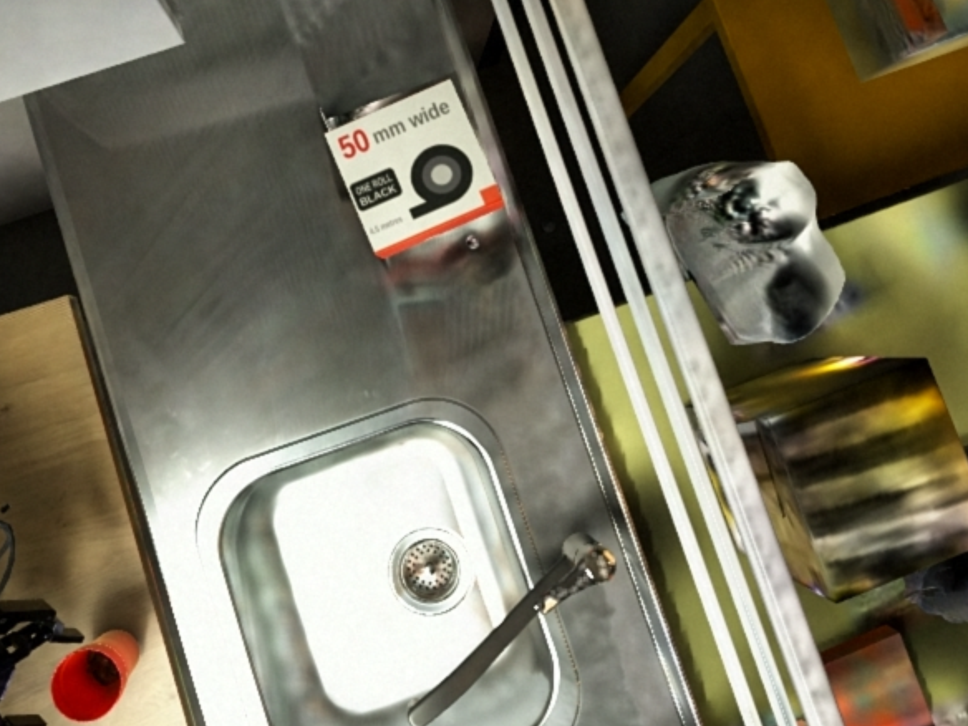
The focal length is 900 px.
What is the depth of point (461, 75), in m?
1.178
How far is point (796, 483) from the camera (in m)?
0.880
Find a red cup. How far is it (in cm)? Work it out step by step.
Pixel: (91, 696)
Endpoints: (70, 719), (114, 629)
Span in the image = √((114 − 70)² + (719 − 629)²) = 100 px
True span ≈ 11.1 cm
Depth = focal length × true span ÷ span in the image = 900 × 11.1 ÷ 100 = 99.9 cm
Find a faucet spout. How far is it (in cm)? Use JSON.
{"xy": [446, 695], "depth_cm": 96.0}
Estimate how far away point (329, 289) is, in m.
1.134
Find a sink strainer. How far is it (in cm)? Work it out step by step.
Pixel: (421, 561)
Endpoints: (430, 538), (430, 601)
Span in the image = 601 − 538 = 63 px
True span ≈ 8.3 cm
Depth = focal length × true span ÷ span in the image = 900 × 8.3 ÷ 63 = 118.6 cm
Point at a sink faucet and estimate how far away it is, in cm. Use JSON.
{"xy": [595, 566], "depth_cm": 101.1}
